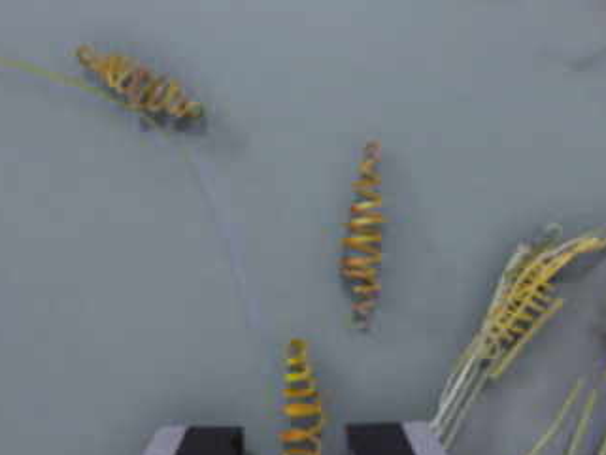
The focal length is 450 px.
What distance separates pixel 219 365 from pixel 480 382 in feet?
0.18

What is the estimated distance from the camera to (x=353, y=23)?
93mm

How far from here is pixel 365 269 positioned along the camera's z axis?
0.315 feet

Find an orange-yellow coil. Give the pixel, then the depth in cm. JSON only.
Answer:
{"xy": [284, 437], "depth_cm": 9.5}

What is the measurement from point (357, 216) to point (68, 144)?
6.4 cm

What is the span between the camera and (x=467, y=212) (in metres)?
0.10

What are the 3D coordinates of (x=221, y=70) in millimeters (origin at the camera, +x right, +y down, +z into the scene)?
(-18, -35, 94)

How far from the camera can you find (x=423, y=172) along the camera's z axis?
0.317 feet

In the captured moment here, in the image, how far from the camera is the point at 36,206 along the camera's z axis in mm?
96

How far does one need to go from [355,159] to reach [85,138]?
59mm

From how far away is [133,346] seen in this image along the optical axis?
0.10 m

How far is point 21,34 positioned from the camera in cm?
9.2

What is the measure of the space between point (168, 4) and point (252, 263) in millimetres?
59

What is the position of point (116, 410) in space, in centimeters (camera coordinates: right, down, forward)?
(-4.0, 3.7, 10.0)

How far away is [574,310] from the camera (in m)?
0.10
